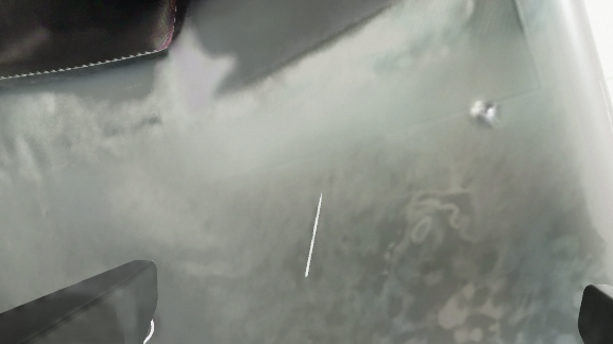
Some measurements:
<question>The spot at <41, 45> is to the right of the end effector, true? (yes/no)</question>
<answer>No.</answer>
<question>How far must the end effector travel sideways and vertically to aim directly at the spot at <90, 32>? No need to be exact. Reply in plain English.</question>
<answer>Move 11 cm to the left and 5 cm up to align with the spot at <90, 32>.</answer>
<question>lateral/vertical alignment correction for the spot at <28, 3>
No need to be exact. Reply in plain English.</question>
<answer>Slide 14 cm to the left and 6 cm up.</answer>
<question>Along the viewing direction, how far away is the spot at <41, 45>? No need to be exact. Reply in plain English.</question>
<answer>Its depth is about 23 cm.</answer>
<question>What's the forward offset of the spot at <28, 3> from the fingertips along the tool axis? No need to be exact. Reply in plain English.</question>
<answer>Roughly 14 cm ahead of the tips.</answer>
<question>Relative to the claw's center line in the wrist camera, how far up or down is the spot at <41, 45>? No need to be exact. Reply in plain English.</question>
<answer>Moving 4 cm up aligns it.</answer>
